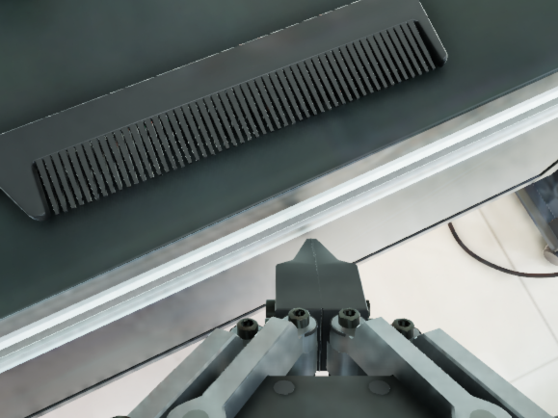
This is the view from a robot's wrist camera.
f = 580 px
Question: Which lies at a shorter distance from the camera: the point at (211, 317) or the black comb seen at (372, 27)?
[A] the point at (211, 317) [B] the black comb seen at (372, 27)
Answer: B

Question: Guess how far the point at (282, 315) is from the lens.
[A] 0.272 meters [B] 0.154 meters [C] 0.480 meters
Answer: B

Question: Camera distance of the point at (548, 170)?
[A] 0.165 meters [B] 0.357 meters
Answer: B

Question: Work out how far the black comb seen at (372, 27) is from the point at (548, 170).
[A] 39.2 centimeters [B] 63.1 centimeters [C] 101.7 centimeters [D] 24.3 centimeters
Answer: D

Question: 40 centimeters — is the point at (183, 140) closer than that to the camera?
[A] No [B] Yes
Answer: B

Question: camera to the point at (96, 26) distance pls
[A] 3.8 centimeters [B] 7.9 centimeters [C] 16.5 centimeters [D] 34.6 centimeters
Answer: C

